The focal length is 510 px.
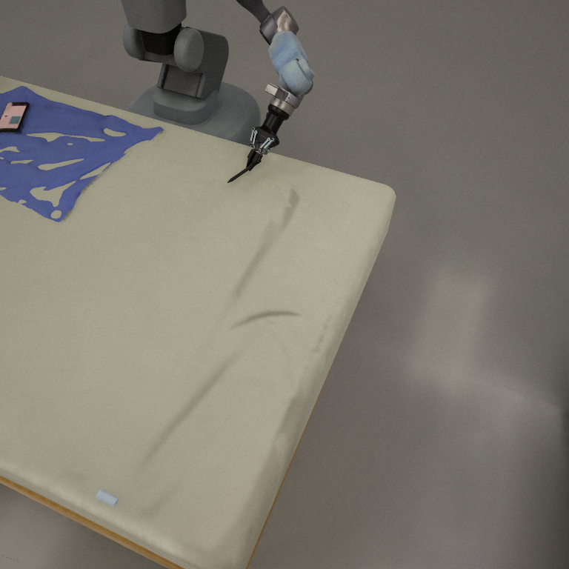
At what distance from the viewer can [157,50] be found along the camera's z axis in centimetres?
183.0

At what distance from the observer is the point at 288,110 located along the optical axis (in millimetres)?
1496

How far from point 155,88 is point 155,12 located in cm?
61.5

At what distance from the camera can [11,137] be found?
1681 mm

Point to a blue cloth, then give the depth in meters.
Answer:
[54, 152], 1.636 meters

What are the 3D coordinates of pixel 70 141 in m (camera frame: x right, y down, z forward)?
(-0.704, -0.468, 1.678)

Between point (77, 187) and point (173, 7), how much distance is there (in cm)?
71.1

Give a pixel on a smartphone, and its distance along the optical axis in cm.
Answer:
(14, 124), 171.0 cm

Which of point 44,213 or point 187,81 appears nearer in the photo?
point 44,213

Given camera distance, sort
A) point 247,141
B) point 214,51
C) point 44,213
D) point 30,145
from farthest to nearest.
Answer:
1. point 247,141
2. point 214,51
3. point 30,145
4. point 44,213

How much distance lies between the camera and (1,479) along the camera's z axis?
1.175 metres

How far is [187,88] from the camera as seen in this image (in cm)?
207.0

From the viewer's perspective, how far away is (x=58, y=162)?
161.6 cm

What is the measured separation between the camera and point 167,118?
2.110 meters

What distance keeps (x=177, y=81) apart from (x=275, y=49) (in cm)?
64.7

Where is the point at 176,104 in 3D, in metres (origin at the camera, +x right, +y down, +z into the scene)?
(-0.435, -0.726, 2.066)

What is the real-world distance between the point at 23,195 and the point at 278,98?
808 mm

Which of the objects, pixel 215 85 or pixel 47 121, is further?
pixel 215 85

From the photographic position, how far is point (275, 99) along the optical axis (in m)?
1.489
